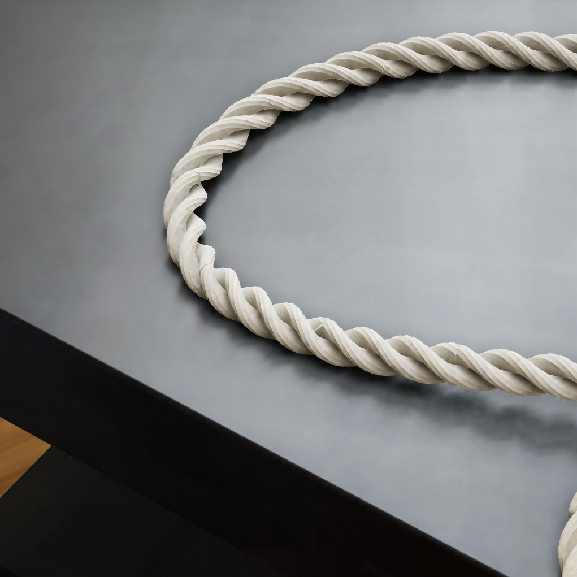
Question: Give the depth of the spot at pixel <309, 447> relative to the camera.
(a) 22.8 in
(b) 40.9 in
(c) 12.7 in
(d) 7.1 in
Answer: a

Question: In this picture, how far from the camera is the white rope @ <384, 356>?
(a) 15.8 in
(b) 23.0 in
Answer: b

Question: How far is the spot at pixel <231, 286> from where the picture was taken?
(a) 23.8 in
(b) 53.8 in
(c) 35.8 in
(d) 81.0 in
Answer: a

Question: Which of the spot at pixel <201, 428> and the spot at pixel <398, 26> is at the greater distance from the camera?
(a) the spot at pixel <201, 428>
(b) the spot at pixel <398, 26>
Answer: b

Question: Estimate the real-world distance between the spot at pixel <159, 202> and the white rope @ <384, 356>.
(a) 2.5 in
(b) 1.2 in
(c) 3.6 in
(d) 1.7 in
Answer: c

